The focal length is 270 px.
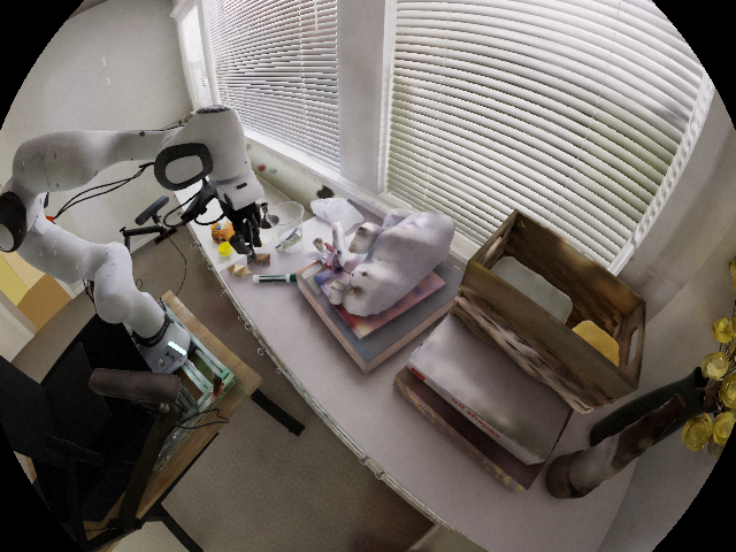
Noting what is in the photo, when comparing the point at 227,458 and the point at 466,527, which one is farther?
the point at 227,458

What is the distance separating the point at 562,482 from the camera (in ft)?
0.873

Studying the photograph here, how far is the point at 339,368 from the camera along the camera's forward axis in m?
0.479

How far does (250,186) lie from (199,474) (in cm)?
161.6

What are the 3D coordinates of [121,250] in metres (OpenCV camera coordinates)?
(-0.640, -0.067, 0.500)

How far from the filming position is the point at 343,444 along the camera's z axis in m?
1.268

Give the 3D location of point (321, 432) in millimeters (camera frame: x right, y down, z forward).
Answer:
(-254, 857, 1306)

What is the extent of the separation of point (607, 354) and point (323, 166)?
88.1 cm

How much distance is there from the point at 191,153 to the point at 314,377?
444 millimetres

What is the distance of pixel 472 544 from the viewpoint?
1.879 ft

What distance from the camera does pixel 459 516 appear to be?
0.975 feet

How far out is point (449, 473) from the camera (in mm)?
351

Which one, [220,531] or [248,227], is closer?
[248,227]

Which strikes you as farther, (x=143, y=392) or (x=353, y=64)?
(x=353, y=64)

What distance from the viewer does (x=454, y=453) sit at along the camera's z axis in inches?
14.68

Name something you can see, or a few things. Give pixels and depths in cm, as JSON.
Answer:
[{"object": "brown open-topped container", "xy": [478, 305], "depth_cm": 35.8}, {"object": "brownish cylinder", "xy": [573, 476], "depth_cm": 25.5}]

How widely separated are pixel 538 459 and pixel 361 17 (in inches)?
34.27

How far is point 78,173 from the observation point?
24.3 centimetres
